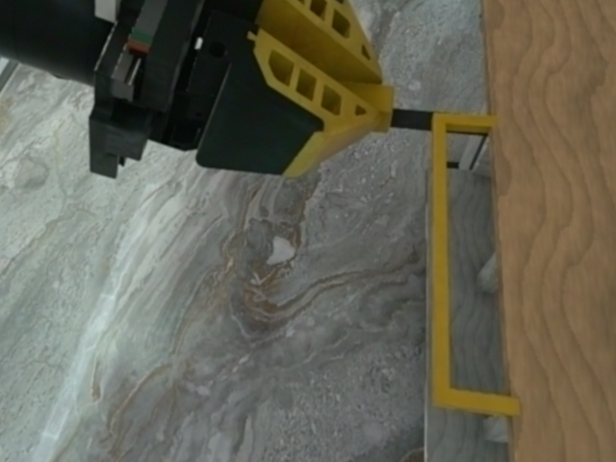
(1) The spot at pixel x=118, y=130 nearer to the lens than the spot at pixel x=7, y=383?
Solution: Yes
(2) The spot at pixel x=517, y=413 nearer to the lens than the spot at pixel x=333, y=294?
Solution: Yes
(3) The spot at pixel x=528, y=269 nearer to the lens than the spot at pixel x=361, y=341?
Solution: Yes
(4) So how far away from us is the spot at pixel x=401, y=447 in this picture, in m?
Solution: 0.314 m
